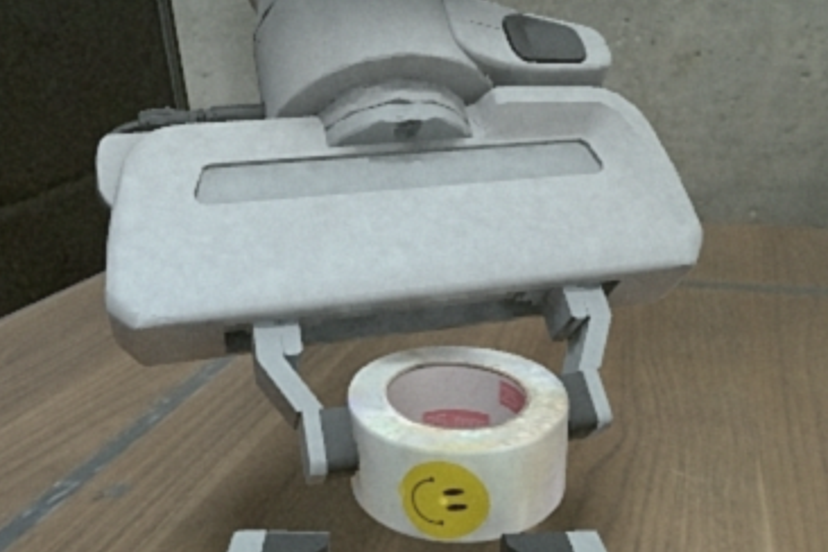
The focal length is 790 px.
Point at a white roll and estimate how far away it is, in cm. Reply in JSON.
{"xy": [473, 394], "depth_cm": 26.0}
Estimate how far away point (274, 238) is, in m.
0.247
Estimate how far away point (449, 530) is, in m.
0.213
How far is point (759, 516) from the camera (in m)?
0.387
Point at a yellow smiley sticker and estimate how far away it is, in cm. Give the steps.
Location: (437, 514)
Opposite edges: (403, 501), (490, 501)
Apparent span = 490 - 403 = 87 px
Real span: about 2.4 cm
Distance = focal length * real span / apparent span = 790 * 2.4 / 87 = 21.8 cm
